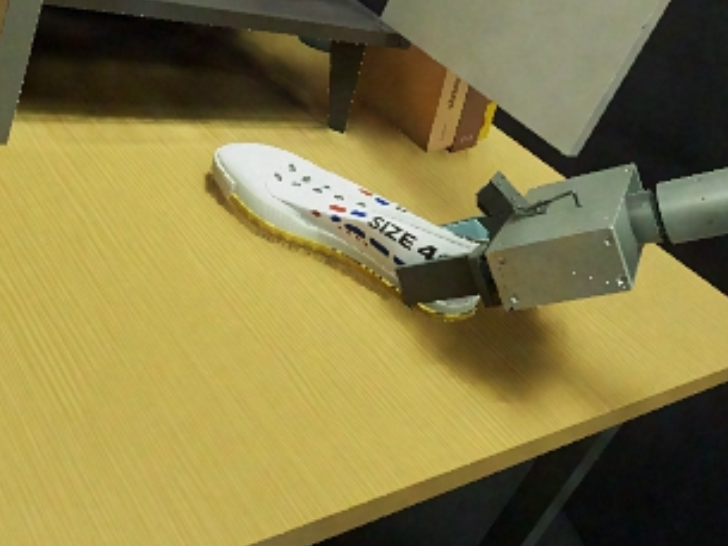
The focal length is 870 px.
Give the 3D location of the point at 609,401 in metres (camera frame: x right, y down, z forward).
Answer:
(0.182, 0.094, 0.697)

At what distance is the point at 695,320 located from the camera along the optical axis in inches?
34.79

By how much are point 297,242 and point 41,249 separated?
203 millimetres

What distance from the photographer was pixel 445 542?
158.3 centimetres

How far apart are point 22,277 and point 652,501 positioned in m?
1.32

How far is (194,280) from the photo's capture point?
0.60 m

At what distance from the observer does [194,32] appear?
1004 millimetres

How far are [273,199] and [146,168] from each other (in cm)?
11.4

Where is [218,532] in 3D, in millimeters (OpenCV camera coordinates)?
(-75, 128, 443)

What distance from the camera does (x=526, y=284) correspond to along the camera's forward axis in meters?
0.59

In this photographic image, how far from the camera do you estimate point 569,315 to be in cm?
78.6

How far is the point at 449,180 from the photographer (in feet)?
3.06

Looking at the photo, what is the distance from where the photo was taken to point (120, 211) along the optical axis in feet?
2.08

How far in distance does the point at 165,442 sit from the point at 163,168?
30.3 centimetres

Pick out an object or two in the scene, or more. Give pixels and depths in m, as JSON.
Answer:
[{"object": "white shoe", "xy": [299, 218], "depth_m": 0.681}]
